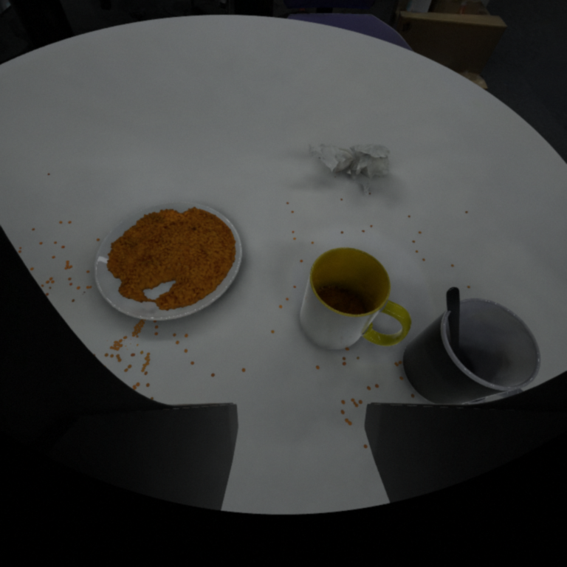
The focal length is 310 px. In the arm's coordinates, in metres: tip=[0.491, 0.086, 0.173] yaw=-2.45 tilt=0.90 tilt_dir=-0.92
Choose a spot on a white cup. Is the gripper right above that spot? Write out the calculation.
White cup: pixel (339, 314)
Where the gripper would land: (276, 443)
Offset right in the picture ≈ 0.055 m
Offset up in the picture ≈ 0.105 m
Picture right, in the arm's axes = (cos(yaw), sin(yaw)) = (cos(-2.45), sin(-2.45)) = (-0.770, -0.638)
Picture up, in the arm's axes = (-sin(yaw), cos(yaw)) = (0.638, -0.770)
Move = offset right × picture right + offset up × picture up = 0.055 × (-0.770, -0.638) + 0.105 × (0.638, -0.770) = (0.025, -0.116) m
Target = tip + move = (0.491, 0.086) + (0.025, -0.116) = (0.516, -0.030) m
Length of the move = √(0.025² + (-0.116)²) = 0.119 m
Lined up (within 0.02 m)? 0.119 ≥ 0.02, so no
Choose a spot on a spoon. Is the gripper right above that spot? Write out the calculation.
Spoon: pixel (455, 327)
Where the gripper would land: (276, 443)
Offset right in the picture ≈ 0.173 m
Offset up in the picture ≈ 0.099 m
Picture right, in the arm's axes = (cos(yaw), sin(yaw)) = (cos(-2.45), sin(-2.45)) = (-0.770, -0.638)
Picture up, in the arm's axes = (-sin(yaw), cos(yaw)) = (0.638, -0.770)
Move = offset right × picture right + offset up × picture up = 0.173 × (-0.770, -0.638) + 0.099 × (0.638, -0.770) = (-0.070, -0.187) m
Target = tip + move = (0.491, 0.086) + (-0.070, -0.187) = (0.421, -0.101) m
Length of the move = √((-0.070)² + (-0.187)²) = 0.200 m
Lined up (within 0.02 m)? 0.200 ≥ 0.02, so no
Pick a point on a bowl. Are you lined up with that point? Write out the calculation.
Bowl: pixel (111, 283)
Where the gripper would land: (276, 443)
Offset right in the picture ≈ -0.210 m
Offset up in the picture ≈ 0.178 m
Picture right, in the arm's axes = (cos(yaw), sin(yaw)) = (cos(-2.45), sin(-2.45)) = (-0.770, -0.638)
Picture up, in the arm's axes = (-sin(yaw), cos(yaw)) = (0.638, -0.770)
Move = offset right × picture right + offset up × picture up = -0.210 × (-0.770, -0.638) + 0.178 × (0.638, -0.770) = (0.275, -0.003) m
Target = tip + move = (0.491, 0.086) + (0.275, -0.003) = (0.766, 0.083) m
Length of the move = √(0.275² + (-0.003)²) = 0.275 m
Lined up (within 0.02 m)? 0.275 ≥ 0.02, so no
